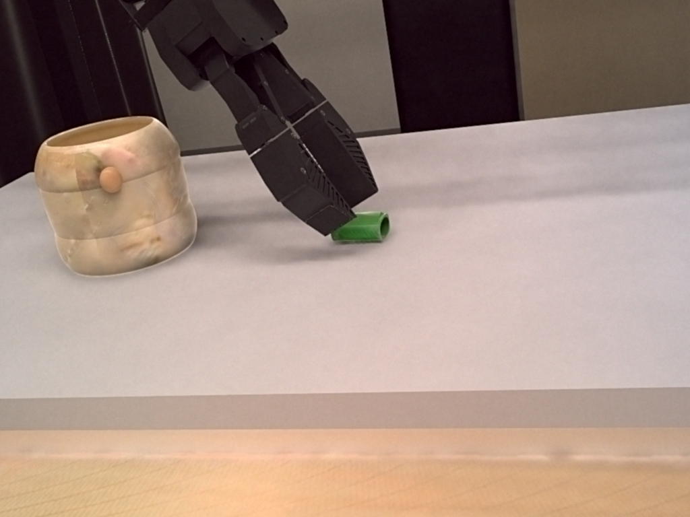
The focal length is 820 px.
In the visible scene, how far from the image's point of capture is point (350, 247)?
0.578m

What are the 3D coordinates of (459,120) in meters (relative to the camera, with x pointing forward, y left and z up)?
(1.017, -0.142, 0.171)

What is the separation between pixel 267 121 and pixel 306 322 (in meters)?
0.135

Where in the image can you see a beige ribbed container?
(110, 196)

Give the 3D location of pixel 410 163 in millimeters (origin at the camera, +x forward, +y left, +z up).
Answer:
(748, -60, 87)

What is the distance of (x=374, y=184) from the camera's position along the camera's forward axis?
0.599 meters

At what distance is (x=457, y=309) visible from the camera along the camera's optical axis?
0.462 m

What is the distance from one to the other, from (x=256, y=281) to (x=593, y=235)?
222 millimetres

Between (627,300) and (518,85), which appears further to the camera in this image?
(518,85)

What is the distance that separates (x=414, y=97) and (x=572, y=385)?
0.694m

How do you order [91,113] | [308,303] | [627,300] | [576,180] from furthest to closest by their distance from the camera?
[91,113] > [576,180] > [308,303] > [627,300]

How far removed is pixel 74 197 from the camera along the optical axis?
0.577 meters

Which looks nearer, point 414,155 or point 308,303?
point 308,303

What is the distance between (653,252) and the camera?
488 millimetres

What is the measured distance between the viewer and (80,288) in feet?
1.938

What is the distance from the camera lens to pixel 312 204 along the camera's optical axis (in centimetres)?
53.8

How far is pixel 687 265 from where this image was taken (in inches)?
18.33

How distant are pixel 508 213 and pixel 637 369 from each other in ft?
0.754
